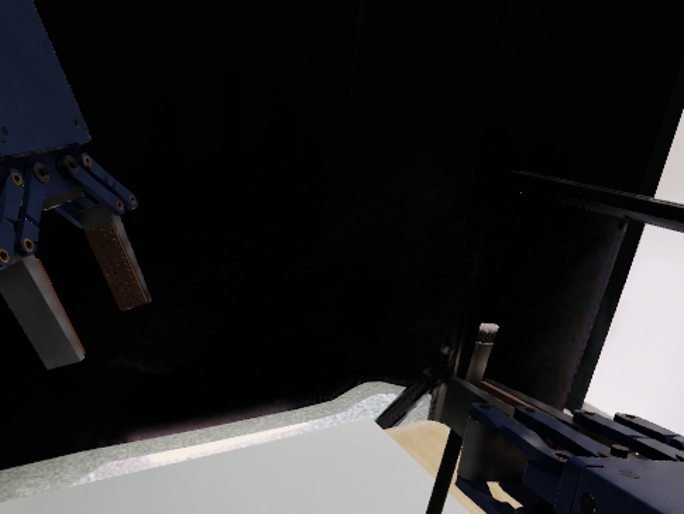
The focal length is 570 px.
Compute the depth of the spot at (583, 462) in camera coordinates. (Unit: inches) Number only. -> 5.9
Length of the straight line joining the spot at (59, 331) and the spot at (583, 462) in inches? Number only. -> 9.1
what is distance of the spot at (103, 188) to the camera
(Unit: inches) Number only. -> 12.9
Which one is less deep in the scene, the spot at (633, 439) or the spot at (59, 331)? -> spot at (633, 439)
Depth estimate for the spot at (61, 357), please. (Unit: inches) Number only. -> 10.5
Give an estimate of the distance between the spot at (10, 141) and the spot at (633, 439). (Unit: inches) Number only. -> 11.1
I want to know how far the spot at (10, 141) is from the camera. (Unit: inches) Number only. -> 10.0
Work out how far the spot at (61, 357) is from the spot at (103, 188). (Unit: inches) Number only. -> 4.3
